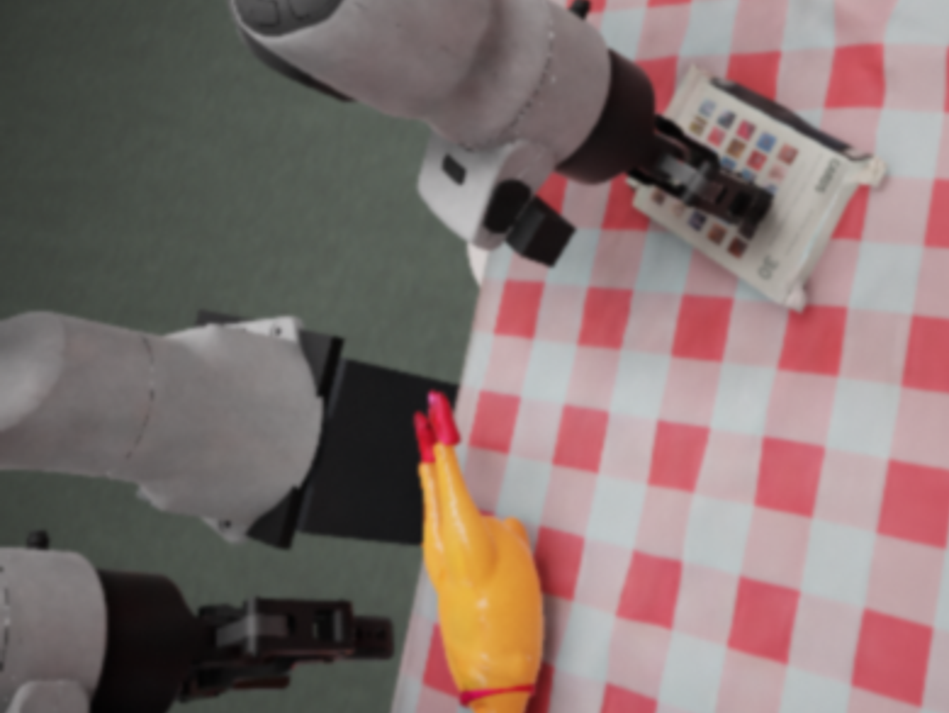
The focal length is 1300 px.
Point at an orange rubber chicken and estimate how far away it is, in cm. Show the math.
Pixel: (480, 573)
Edge pixels: (440, 631), (542, 608)
Span in pixels = √((542 − 440)² + (631 − 608)²) = 105 px
True span ≈ 6.5 cm
Distance from the camera = focal length × true span / span in pixels = 1300 × 6.5 / 105 = 80.5 cm
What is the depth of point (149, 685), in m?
0.598
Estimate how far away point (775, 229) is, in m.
0.788
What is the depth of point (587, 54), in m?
0.658
